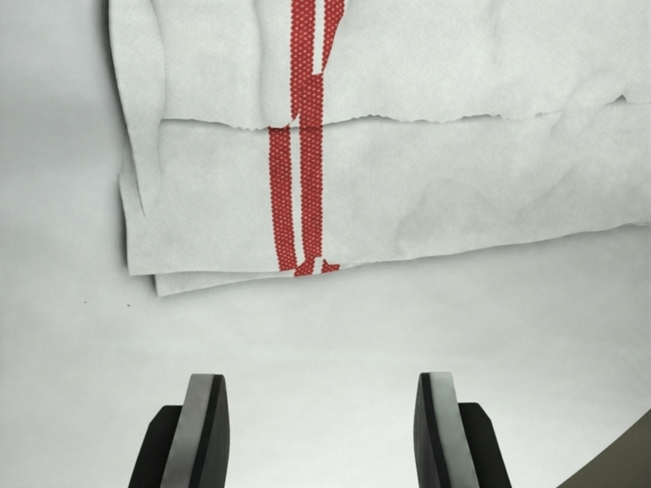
Could you estimate how far the surface at (280, 185) is from the camera, in inches? Roughly is fine.
=> roughly 13 in
Give the depth of the surface at (207, 35) relative to the camera. Give it in inches. Roughly is fine.
=> roughly 11 in
Which is further off, the surface at (305, 405) or the surface at (11, 11)?
=> the surface at (305, 405)
Taking depth into account, what's the distance between the surface at (280, 185) and the surface at (11, 11), in inches? Roughly is fine.
=> roughly 5 in
Pick the farther one: the surface at (530, 267) or the surface at (170, 142).
=> the surface at (530, 267)
Work out how far the surface at (451, 316) is from the camera's viewpoint. Give it in inches. Roughly is fine.
=> roughly 16 in
Compute the norm of the vector from the surface at (170, 142) to the surface at (207, 35). Give it in inches. Roughly is fine.
=> roughly 2 in
